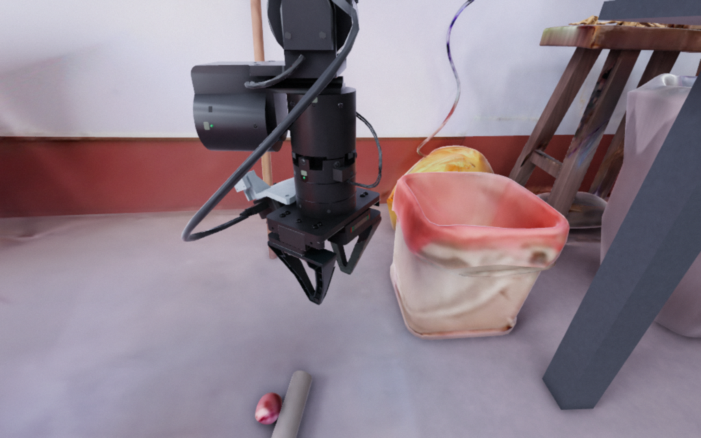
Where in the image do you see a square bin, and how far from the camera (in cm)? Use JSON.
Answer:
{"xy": [495, 223], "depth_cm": 57.8}

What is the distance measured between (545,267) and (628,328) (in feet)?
0.379

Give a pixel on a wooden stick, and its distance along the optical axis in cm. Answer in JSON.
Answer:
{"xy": [259, 20], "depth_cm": 57.0}

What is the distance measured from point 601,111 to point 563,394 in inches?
19.19

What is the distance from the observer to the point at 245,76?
0.252 meters

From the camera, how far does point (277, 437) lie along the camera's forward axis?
1.133 ft

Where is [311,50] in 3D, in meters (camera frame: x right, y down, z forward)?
(-0.026, -0.111, 0.219)

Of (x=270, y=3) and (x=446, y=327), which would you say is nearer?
(x=270, y=3)

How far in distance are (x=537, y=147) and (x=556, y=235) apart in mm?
426

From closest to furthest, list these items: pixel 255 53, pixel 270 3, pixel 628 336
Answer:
pixel 270 3 → pixel 628 336 → pixel 255 53

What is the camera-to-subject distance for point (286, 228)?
0.286m

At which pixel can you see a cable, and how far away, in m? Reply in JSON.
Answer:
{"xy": [432, 135], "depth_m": 0.738}

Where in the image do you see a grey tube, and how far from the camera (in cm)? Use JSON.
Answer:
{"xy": [294, 403], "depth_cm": 37.7}

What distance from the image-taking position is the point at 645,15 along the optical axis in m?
0.215

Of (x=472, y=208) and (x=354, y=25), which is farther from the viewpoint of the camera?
(x=472, y=208)

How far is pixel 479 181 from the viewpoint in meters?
0.578

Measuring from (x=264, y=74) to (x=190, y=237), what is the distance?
0.133 meters

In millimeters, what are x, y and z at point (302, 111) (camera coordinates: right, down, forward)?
(-24, -53, 162)

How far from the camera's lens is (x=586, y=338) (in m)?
0.368

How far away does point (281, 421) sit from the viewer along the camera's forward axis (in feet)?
1.180

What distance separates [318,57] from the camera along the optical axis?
22.1 cm

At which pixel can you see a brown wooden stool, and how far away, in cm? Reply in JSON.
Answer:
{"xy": [618, 67], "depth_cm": 56.6}
